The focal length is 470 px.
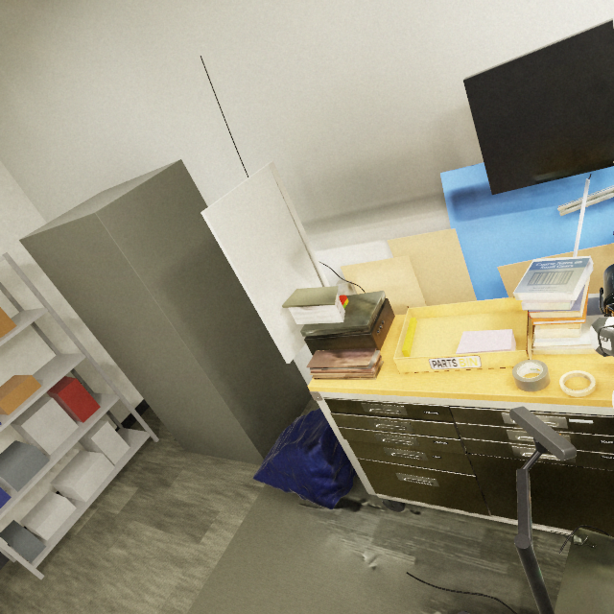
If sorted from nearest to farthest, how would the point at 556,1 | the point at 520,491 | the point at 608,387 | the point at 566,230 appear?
the point at 520,491, the point at 608,387, the point at 556,1, the point at 566,230

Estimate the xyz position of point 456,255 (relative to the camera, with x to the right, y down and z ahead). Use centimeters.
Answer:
(73.6, -25.3, 230.9)

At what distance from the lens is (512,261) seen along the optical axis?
219.0 cm

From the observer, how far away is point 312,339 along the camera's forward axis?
7.235 ft

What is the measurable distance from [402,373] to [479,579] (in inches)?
39.96

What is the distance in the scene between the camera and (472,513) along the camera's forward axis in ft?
7.016

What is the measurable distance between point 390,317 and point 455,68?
42.20 inches

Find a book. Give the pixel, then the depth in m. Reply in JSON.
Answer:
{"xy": [540, 285], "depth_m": 1.634}

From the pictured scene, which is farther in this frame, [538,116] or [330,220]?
[330,220]

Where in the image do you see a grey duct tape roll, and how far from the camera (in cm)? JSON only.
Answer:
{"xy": [524, 368], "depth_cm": 163.1}

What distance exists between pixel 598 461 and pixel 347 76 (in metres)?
1.792

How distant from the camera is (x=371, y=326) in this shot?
2.076 m

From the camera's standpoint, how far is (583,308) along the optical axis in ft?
5.199

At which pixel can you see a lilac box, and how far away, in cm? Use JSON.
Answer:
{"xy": [508, 342], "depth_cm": 170.1}

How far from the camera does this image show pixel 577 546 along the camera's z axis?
1328 millimetres

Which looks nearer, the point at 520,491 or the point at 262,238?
the point at 520,491

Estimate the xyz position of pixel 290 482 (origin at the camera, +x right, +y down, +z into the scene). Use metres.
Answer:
(-0.097, 1.009, 2.696)

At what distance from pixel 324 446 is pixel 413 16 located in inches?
78.52

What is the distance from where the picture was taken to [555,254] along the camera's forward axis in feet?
6.811

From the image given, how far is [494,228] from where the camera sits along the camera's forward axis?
2134mm
